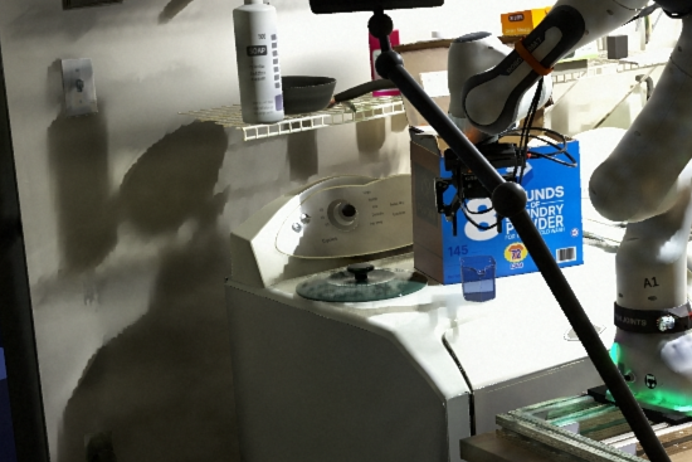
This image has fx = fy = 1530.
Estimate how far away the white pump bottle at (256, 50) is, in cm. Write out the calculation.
True size ≈ 7.9 cm
Edge pixels: (236, 52), (279, 49)
Size in pixels = √((279 − 236)² + (52 − 49)²) = 43 px
Depth = focal length × true size ÷ size in pixels = 1530 × 7.9 ÷ 43 = 281.1 cm
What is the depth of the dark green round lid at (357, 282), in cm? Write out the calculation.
True size ≈ 24.4 cm
Edge pixels: (295, 287), (427, 278)
Size in pixels = √((427 − 295)² + (287 − 278)²) = 132 px
Depth = focal length × true size ÷ size in pixels = 1530 × 24.4 ÷ 132 = 282.8 cm
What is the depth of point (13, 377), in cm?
304.2
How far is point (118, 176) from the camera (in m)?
3.031
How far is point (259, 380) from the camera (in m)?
2.946
